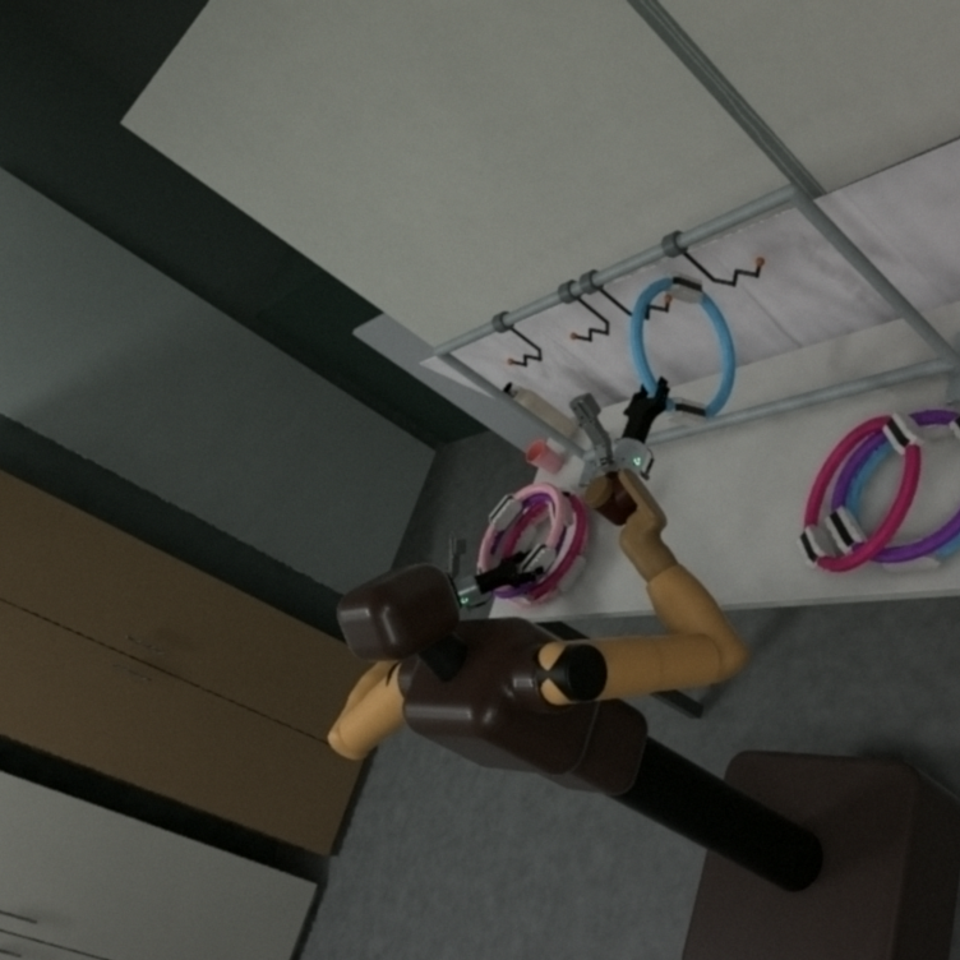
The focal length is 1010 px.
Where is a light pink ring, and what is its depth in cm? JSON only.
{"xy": [497, 524], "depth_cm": 245.4}
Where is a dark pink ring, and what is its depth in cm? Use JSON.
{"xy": [821, 557], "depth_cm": 172.0}
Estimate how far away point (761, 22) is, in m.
1.790
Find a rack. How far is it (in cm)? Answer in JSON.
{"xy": [959, 374], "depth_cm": 173.7}
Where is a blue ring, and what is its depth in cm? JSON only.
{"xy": [678, 285], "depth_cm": 193.1}
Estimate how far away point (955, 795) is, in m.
2.076
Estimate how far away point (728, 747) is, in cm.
268.0
